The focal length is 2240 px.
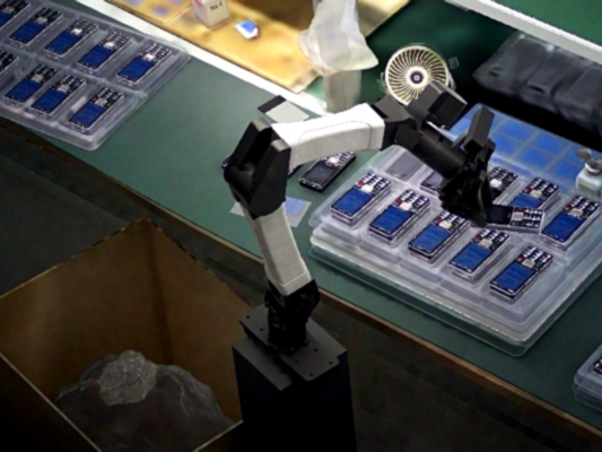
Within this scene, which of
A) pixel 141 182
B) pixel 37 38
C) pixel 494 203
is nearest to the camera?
pixel 494 203

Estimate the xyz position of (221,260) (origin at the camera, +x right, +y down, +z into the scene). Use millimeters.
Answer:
(-179, 78, 5071)

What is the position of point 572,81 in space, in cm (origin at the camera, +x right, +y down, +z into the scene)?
(50.5, -26.8, 417.1)

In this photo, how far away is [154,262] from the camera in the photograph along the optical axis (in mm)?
4578

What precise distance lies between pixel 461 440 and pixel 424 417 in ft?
0.331

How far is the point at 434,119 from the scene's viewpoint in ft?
11.819

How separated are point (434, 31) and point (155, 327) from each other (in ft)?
2.864

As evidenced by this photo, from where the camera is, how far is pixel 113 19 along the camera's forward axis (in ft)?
14.771

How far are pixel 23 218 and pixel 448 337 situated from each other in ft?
5.674

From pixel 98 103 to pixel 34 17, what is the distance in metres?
0.324

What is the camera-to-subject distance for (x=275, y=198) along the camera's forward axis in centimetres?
349.4

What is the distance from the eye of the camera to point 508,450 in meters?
4.580

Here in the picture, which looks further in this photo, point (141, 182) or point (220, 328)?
point (220, 328)

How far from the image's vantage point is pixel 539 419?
4635 millimetres

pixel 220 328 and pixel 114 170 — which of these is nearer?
pixel 114 170

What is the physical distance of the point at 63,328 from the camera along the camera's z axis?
14.815 feet

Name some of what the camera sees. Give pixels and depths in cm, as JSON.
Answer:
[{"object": "clear tray", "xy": [472, 292], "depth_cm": 370.8}]

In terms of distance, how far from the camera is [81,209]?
502.2 cm
